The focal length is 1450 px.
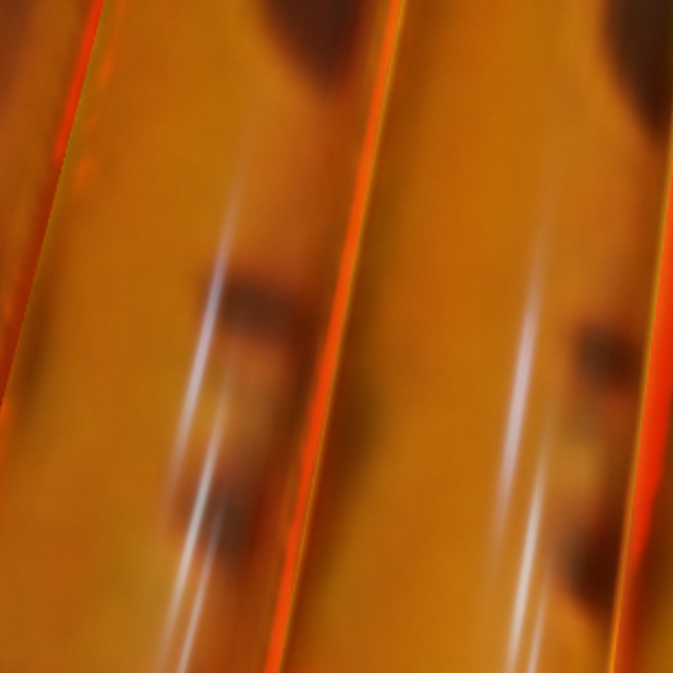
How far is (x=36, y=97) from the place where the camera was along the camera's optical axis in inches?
2.96

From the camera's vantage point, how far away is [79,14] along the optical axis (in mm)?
79

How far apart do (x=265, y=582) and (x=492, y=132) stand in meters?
0.02

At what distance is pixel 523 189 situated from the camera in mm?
69

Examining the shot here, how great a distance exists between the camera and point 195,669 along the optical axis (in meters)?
0.06

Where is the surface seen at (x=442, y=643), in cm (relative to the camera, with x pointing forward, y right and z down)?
(6.2, 0.5, 1.3)

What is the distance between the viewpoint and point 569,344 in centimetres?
6.7

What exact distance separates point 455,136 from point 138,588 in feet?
0.09

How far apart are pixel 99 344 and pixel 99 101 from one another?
0.01 m

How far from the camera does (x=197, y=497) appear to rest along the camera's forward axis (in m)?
0.07

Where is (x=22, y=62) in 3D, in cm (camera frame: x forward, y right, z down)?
(7.5, -1.6, -1.4)

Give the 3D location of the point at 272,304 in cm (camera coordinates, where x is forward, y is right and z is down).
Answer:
(6.9, -0.3, -0.1)

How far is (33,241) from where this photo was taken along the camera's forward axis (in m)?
0.07

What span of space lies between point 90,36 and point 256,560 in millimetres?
31

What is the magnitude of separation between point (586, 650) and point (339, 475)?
0.045 ft

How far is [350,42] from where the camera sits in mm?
75

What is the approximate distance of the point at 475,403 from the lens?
6.6 cm

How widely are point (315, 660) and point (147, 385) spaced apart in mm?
15
